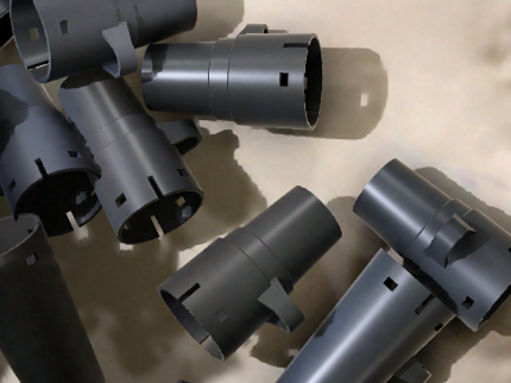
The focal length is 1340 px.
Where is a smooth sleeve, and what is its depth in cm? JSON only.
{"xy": [371, 324], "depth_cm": 33.3}
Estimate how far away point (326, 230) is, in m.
0.34
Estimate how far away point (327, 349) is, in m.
0.34
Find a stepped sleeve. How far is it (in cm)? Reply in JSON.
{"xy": [185, 82], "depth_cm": 34.8}
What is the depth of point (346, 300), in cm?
34.0
